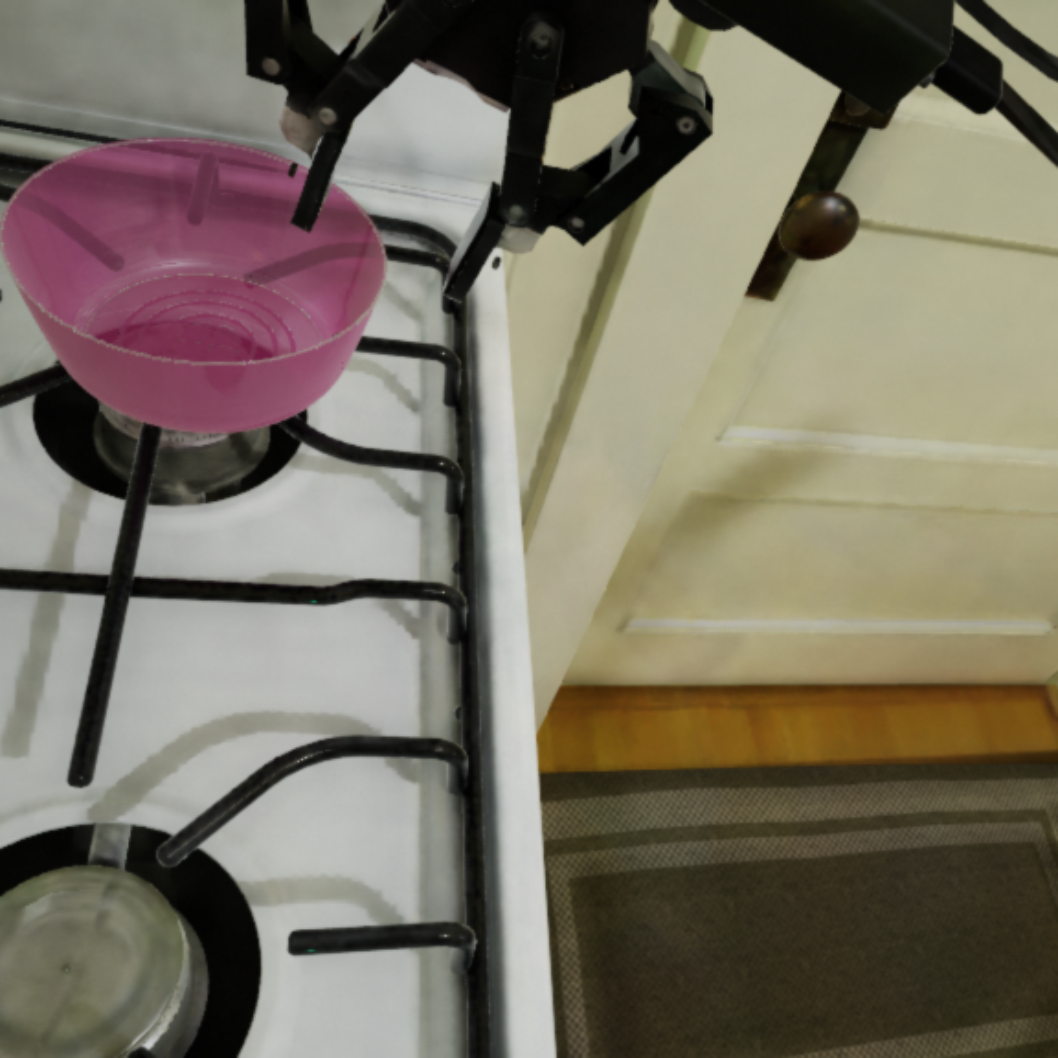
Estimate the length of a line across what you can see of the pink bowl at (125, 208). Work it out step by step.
Actual size ≈ 12.0 cm
Opposite edges: (11, 198), (352, 353)
Size in pixels = sqrt((352 - 11)^2 + (353 - 198)^2) = 375 px
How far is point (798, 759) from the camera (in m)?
1.490
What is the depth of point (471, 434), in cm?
45.2
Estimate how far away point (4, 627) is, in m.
0.370
